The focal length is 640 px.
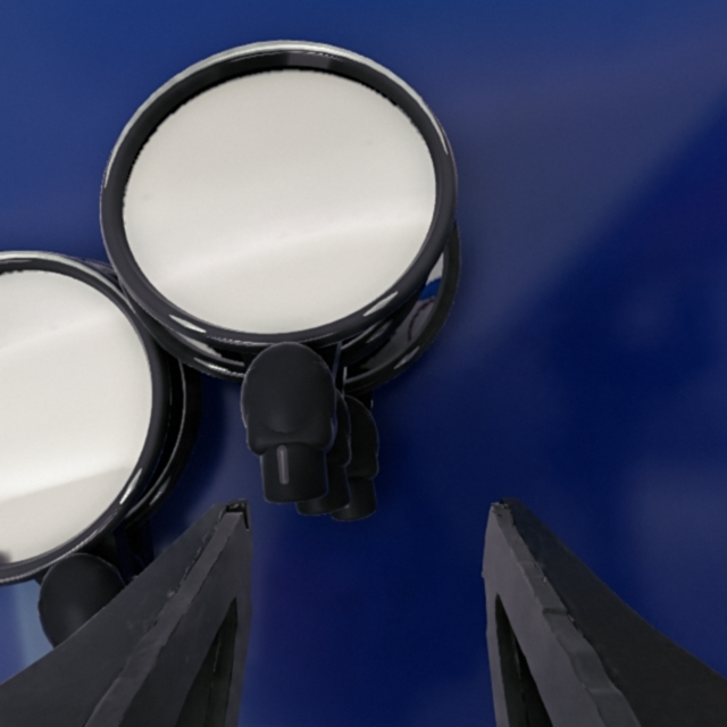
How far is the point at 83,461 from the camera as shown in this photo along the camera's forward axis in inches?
5.83

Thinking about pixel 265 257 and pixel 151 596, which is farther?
pixel 265 257

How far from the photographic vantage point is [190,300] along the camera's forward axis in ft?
0.449

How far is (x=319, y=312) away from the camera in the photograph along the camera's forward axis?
0.442 ft

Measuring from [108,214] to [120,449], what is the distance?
5.3 centimetres

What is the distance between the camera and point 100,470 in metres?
0.148

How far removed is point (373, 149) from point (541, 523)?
0.095 meters

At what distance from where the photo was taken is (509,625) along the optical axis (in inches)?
3.50

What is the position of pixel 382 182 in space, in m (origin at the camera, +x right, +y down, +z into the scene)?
(0.004, -0.041, 0.144)

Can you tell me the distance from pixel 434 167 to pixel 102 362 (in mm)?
91

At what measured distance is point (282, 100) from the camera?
0.502ft

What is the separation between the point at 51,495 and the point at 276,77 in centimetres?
11.2

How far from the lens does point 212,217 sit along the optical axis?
0.466ft

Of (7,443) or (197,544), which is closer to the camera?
(197,544)

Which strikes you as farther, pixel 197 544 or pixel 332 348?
pixel 332 348

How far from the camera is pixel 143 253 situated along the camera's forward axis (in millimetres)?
141

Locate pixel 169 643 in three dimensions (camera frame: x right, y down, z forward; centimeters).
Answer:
(-1.8, 2.7, 6.1)
